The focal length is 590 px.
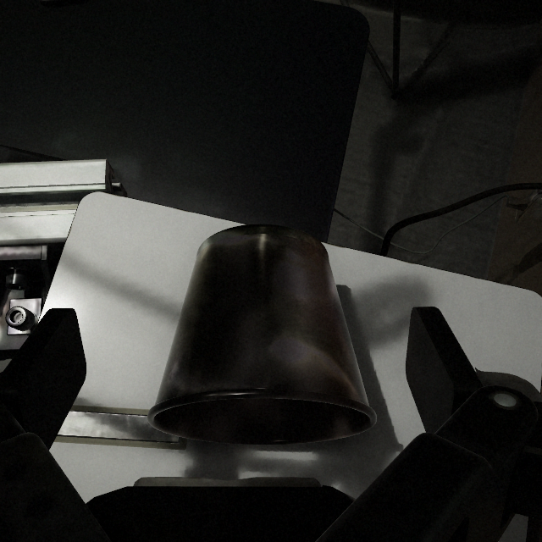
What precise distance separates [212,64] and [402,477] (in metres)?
0.292

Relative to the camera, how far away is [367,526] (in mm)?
77

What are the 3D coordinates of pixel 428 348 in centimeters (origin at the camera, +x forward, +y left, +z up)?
(13.4, -3.6, -1.8)

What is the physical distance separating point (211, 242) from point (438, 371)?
0.097 m

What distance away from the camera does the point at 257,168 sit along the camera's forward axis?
31.4cm

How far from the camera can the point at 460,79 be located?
1.168 m

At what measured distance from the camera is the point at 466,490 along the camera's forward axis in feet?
0.272

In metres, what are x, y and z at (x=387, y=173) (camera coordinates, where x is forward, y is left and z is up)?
(1.116, -0.222, 0.187)

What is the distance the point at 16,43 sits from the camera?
336 millimetres

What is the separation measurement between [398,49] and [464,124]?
218mm

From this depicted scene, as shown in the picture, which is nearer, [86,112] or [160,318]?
[160,318]

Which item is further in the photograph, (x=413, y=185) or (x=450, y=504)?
(x=413, y=185)

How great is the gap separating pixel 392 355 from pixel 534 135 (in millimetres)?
915

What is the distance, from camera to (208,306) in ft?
0.592

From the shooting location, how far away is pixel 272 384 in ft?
0.524

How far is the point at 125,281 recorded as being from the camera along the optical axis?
9.31 inches

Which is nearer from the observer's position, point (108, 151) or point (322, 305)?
point (322, 305)

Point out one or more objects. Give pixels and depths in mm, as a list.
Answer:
- dark cup (285, 304): 177 mm
